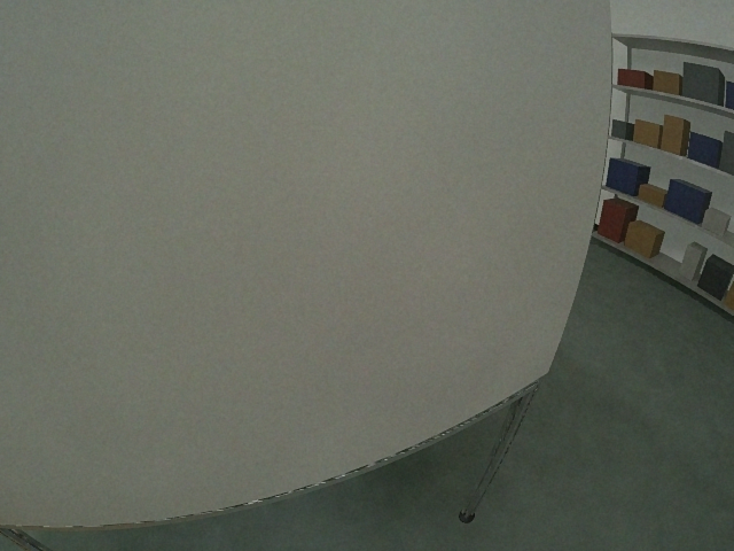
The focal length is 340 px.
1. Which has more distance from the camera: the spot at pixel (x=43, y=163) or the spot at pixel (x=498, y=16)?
the spot at pixel (x=498, y=16)
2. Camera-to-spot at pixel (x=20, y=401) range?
157 millimetres
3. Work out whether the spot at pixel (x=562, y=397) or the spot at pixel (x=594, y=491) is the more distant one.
the spot at pixel (x=562, y=397)
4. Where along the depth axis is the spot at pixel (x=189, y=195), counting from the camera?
170 millimetres
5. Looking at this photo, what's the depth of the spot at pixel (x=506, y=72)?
216 millimetres
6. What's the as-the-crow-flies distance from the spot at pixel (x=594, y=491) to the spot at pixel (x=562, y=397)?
472 millimetres
